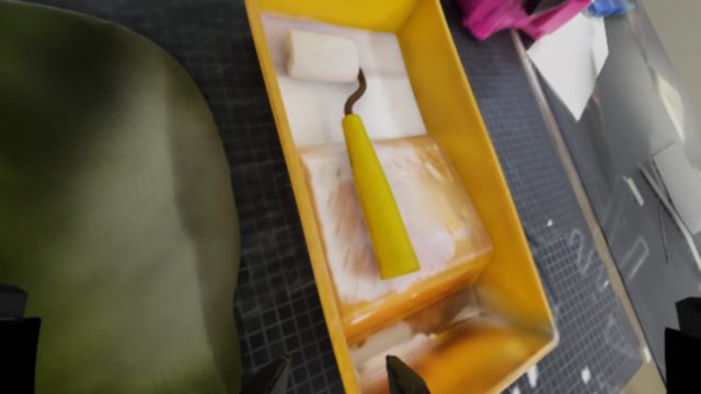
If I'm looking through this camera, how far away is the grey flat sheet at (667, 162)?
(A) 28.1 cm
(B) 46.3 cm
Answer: (B) 46.3 cm
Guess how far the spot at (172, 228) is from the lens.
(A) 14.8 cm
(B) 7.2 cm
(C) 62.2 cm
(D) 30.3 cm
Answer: (A) 14.8 cm
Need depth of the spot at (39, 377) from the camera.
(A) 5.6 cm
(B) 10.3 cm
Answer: (B) 10.3 cm
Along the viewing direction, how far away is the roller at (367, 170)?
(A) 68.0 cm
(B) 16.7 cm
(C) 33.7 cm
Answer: (B) 16.7 cm
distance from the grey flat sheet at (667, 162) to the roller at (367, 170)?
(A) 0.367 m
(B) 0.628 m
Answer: (B) 0.628 m
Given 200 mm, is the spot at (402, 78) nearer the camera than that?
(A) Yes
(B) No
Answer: (B) No
